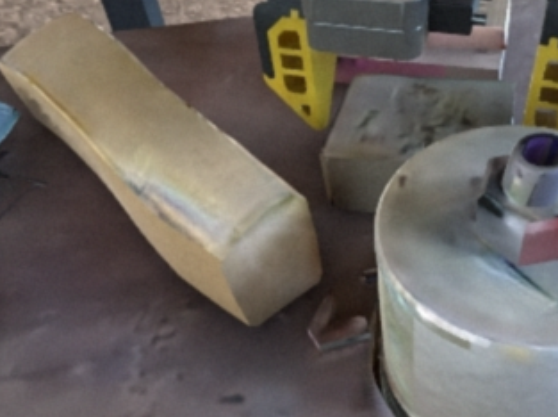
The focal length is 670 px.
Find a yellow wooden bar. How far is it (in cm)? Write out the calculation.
Pixel: (72, 65)
Endpoints: (125, 210), (203, 117)
Apparent size = sqrt((203 - 125)**2 + (210 - 117)**2) = 121 px
Real size ~ 5.9 cm
Distance = focal length * real size / apparent size = 670 * 5.9 / 121 = 32.7 cm
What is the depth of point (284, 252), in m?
0.274
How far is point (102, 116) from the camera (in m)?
0.321
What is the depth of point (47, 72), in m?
0.354
